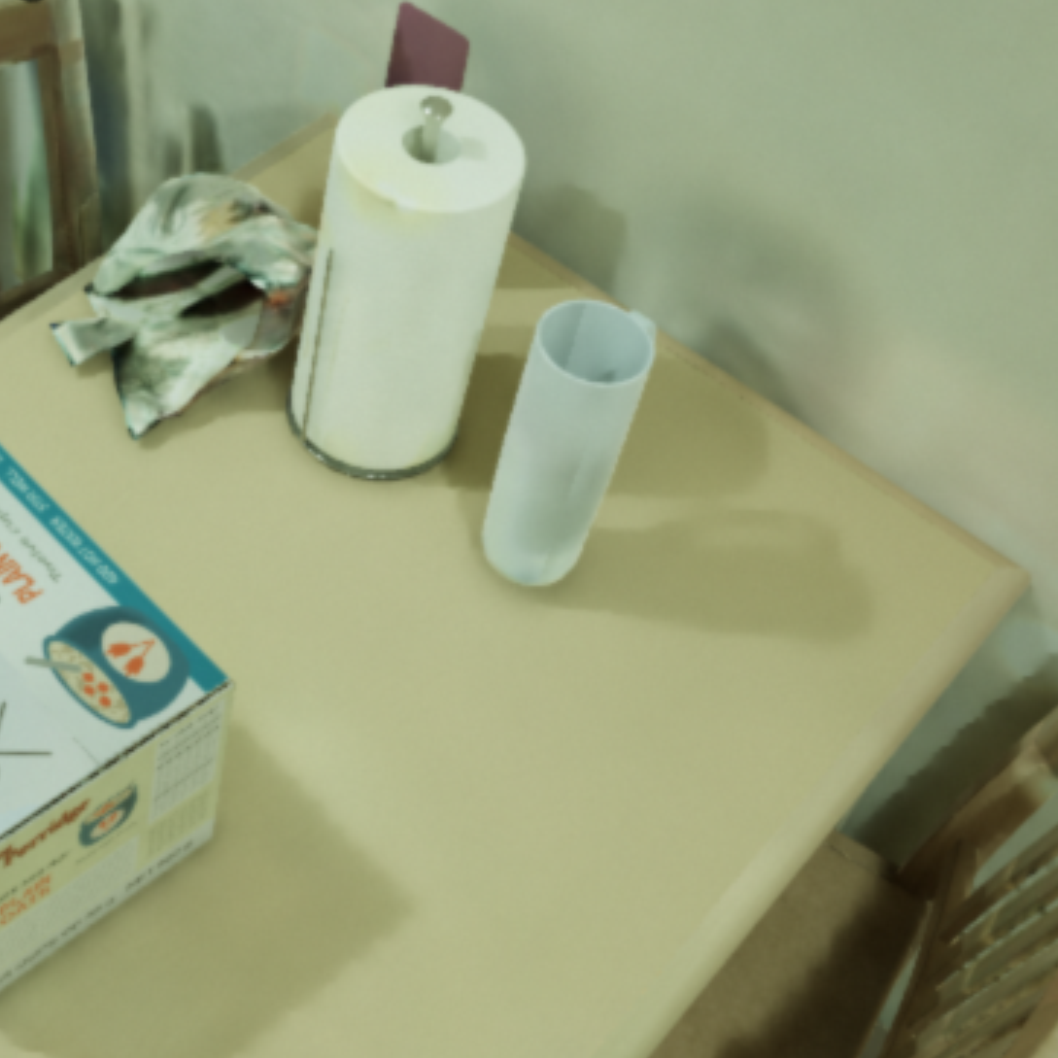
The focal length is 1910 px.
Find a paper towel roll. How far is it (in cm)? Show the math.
Position in the image: (377, 392)
Endpoints: (315, 262), (492, 294)
Size in pixels = √((492 − 315)² + (294 − 262)²) = 180 px
Actual size ≈ 13.3 cm
Distance = focal length × actual size / size in pixels = 1910 × 13.3 / 180 = 141.1 cm
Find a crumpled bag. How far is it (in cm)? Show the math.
Position in the image: (179, 298)
Endpoints: (119, 398), (273, 202)
Size in pixels = √((273 − 119)² + (398 − 202)²) = 249 px
Actual size ≈ 20.0 cm
Distance = focal length × actual size / size in pixels = 1910 × 20.0 / 249 = 153.4 cm
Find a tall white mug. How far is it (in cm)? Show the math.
Position in the image: (558, 441)
Endpoints: (507, 427), (617, 459)
Size in pixels = √((617 − 507)² + (459 − 427)²) = 115 px
Actual size ≈ 8.0 cm
Distance = focal length × actual size / size in pixels = 1910 × 8.0 / 115 = 132.9 cm
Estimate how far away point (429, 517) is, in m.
1.499
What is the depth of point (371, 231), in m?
1.337
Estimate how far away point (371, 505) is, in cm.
150.0
